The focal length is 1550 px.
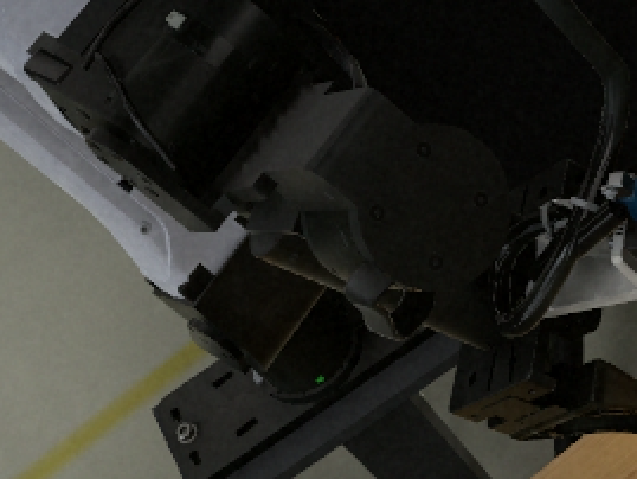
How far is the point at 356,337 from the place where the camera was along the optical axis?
3.108 feet

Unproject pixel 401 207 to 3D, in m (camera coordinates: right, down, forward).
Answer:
(0.027, -0.011, 0.518)

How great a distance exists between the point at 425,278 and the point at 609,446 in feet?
1.27

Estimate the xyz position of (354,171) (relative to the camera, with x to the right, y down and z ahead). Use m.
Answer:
(0.012, -0.022, 0.513)

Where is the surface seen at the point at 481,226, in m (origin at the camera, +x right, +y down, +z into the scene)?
(0.055, -0.004, 0.528)

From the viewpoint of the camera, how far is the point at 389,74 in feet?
4.84

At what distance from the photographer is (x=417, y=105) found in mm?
1442

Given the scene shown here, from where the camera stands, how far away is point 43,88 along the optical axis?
0.59 meters

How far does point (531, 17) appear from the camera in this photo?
144.0cm

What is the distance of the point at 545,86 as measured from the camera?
1392 millimetres

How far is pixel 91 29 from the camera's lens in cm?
58.3

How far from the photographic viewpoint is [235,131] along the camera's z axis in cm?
58.0

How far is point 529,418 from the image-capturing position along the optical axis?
2.073 ft
